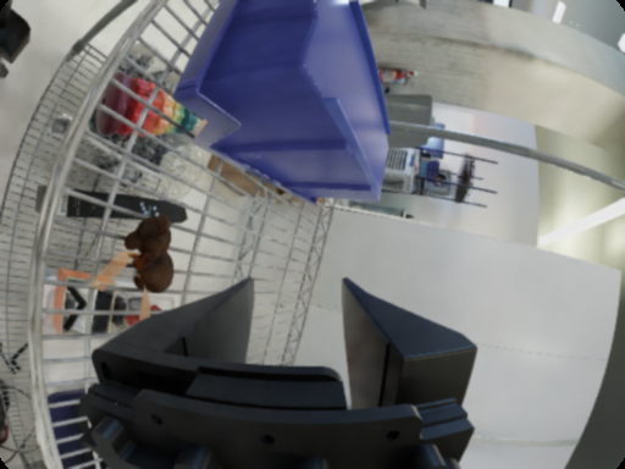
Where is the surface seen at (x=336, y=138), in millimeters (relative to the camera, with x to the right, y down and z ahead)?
(18, -72, 190)

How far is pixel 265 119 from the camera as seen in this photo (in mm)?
169

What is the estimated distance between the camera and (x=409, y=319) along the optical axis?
7.1 centimetres

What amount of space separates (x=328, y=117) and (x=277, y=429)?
0.165 metres

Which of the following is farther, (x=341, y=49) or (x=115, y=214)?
(x=115, y=214)

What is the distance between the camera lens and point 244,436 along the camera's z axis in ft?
0.107

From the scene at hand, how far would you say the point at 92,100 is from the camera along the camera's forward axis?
0.110 meters

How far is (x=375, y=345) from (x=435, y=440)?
0.115 ft

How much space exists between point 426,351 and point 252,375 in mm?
38

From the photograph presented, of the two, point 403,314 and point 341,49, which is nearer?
point 403,314

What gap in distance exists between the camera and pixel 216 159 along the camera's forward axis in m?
1.110

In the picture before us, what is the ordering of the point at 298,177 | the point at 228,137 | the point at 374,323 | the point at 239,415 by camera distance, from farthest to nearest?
the point at 298,177
the point at 228,137
the point at 374,323
the point at 239,415

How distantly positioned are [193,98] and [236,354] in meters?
0.124

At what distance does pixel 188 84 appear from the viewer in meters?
0.111

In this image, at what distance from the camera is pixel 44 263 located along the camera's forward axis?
0.100 metres

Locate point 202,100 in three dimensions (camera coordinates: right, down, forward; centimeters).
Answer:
(-5.8, -7.0, 11.8)

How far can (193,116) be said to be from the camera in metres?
0.584
